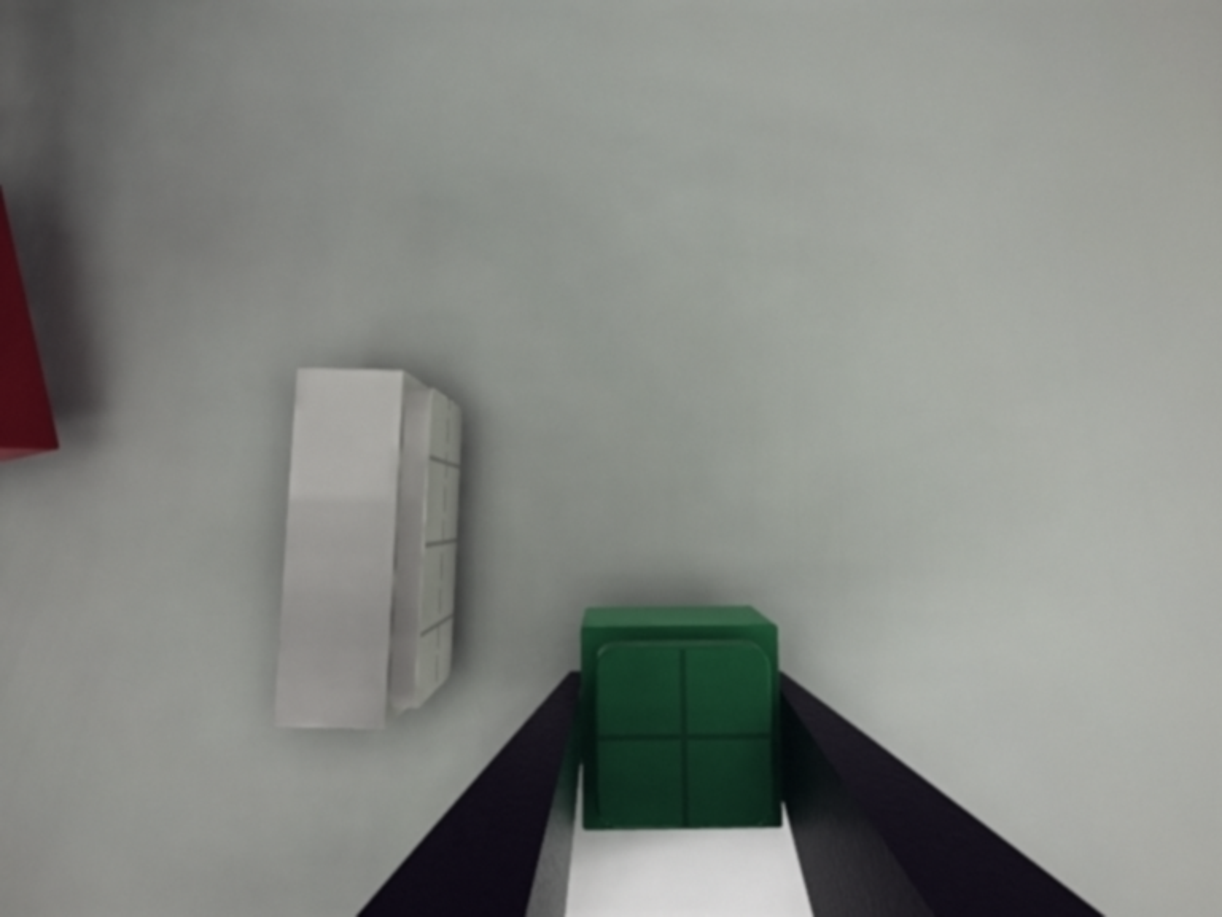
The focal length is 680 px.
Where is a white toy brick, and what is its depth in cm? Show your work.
Pixel: (396, 521)
Edge pixels: (359, 729), (383, 369)
Span in pixels = √((383 - 359)² + (729 - 369)²) = 361 px
Physical span ≈ 6.3 cm
Distance from the camera = focal length · physical span / span in pixels = 680 · 6.3 / 361 = 11.9 cm
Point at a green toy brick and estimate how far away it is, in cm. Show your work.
Pixel: (653, 766)
Edge pixels: (679, 606), (682, 829)
Span in pixels = √((682 - 679)² + (829 - 606)²) = 223 px
Physical span ≈ 3.4 cm
Distance from the camera = focal length · physical span / span in pixels = 680 · 3.4 / 223 = 10.4 cm
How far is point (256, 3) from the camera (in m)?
0.163
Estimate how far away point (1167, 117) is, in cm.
16.1
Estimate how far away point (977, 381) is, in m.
0.156
